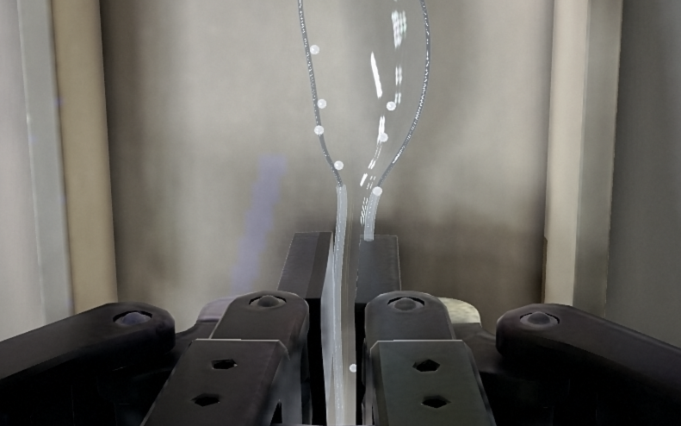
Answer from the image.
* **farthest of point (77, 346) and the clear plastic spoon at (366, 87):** The clear plastic spoon at (366, 87)
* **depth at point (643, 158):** 195 mm
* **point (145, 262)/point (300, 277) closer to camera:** Point (300, 277)
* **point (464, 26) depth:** 188 mm
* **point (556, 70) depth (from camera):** 185 mm
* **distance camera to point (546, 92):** 191 mm
